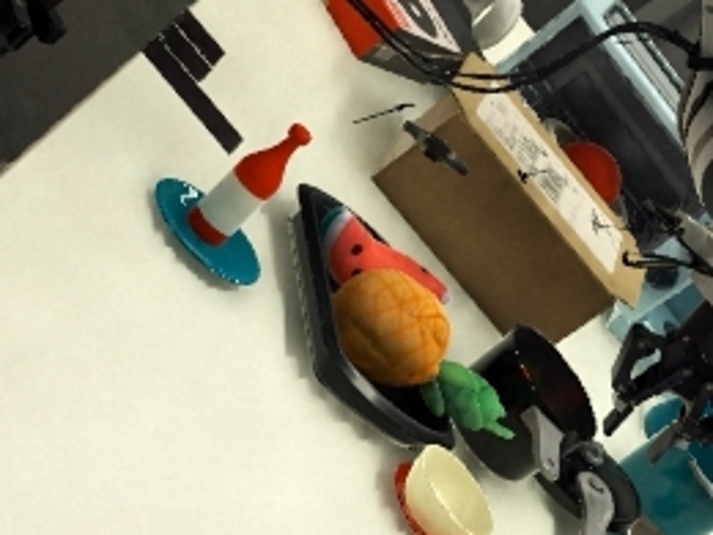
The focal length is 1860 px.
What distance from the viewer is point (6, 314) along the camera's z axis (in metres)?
1.100

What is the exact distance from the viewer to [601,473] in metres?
1.646

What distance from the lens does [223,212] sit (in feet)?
4.411

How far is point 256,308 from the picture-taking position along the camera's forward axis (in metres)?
1.374

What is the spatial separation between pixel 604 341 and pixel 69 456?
1.074 metres

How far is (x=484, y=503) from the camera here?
1393mm

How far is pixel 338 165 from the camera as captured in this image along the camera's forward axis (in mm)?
1698

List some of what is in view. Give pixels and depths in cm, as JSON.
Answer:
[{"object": "black tray", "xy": [393, 423], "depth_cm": 140.4}, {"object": "plush pineapple", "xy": [379, 344], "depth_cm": 141.1}, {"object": "cream bowl", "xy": [440, 492], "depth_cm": 139.8}]

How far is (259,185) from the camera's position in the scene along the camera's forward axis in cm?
133.5

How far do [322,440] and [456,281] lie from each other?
466 mm

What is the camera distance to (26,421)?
3.433ft

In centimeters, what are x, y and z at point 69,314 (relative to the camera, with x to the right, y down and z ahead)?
(-17.5, 2.9, 115.7)

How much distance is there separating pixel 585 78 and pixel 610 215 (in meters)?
0.355

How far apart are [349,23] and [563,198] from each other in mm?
316

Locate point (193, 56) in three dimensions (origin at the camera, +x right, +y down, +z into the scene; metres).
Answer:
(-0.135, -0.175, 1.577)
